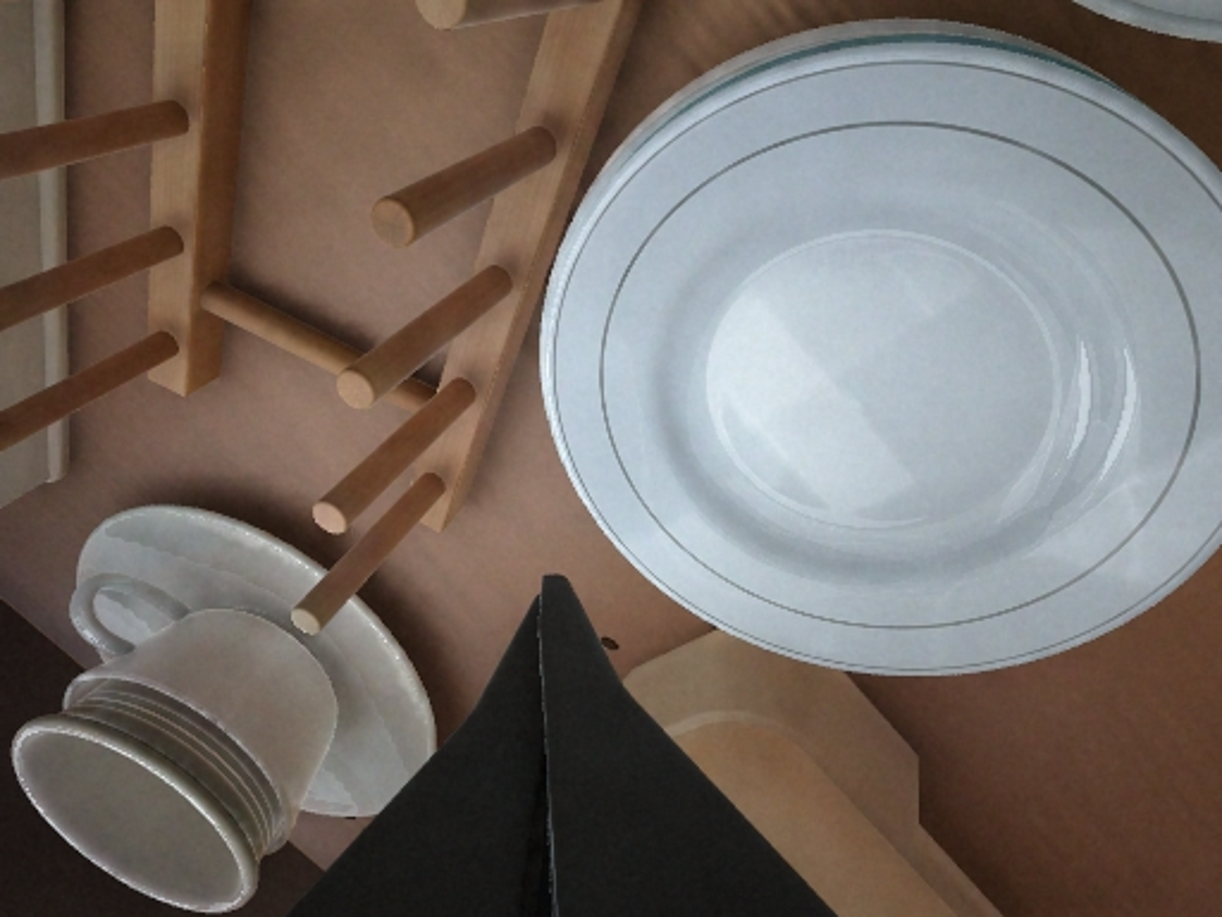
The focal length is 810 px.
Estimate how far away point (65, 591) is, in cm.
40.6
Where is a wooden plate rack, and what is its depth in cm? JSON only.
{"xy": [602, 29], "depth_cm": 18.4}
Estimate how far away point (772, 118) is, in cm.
14.6
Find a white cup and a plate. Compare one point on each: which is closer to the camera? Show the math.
White cup: at (156, 782), depth ≈ 35.1 cm
Plate: at (905, 287), depth ≈ 16.5 cm
Depths: 16.5 < 35.1
Closer: plate
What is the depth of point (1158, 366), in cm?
15.0
